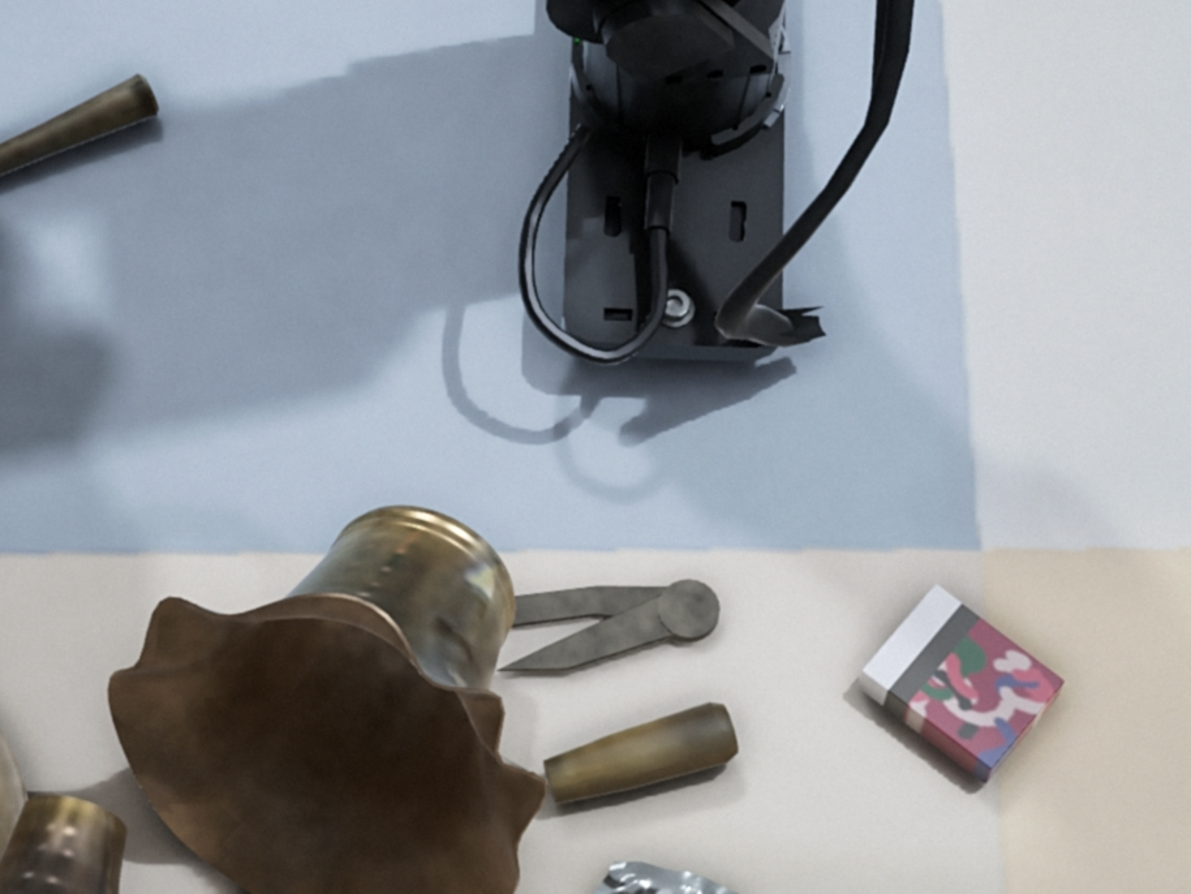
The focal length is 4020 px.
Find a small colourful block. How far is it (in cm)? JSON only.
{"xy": [976, 709], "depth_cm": 123.2}
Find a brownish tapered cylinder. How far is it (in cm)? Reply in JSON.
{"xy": [583, 768], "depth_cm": 121.8}
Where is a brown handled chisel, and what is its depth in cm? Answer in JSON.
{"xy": [43, 140], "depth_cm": 131.2}
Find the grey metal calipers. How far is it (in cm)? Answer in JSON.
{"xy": [663, 610], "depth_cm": 125.3}
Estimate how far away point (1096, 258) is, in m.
1.315
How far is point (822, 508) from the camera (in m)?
1.275
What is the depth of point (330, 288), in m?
1.304
